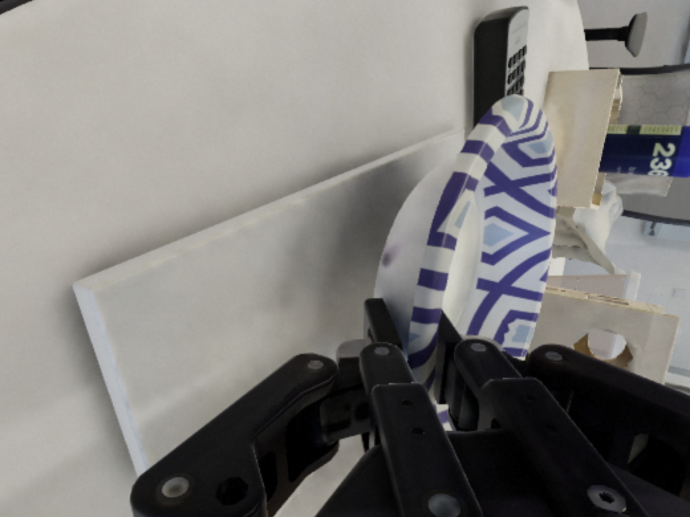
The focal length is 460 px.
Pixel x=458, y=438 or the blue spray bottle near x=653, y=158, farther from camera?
Comparing the blue spray bottle near x=653, y=158 and pixel x=458, y=438, the more distant object is the blue spray bottle near x=653, y=158.
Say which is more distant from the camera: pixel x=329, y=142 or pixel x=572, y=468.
Between pixel x=329, y=142 and pixel x=572, y=468, the more distant from the lens is pixel x=329, y=142.
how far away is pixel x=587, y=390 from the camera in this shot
The z-distance from the camera to pixel x=587, y=390 is 11.2 centimetres.
